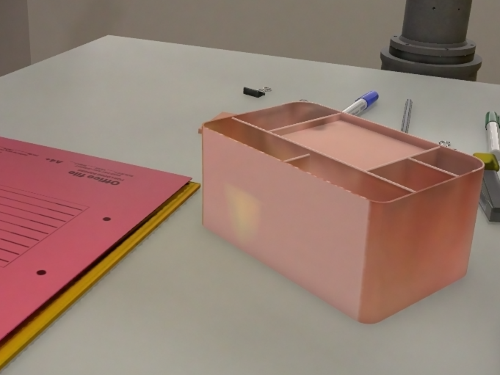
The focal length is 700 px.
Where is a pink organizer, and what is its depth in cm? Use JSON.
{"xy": [346, 205], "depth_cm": 48.4}
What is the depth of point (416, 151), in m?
0.58
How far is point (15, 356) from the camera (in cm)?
46.0
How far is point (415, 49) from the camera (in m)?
1.13
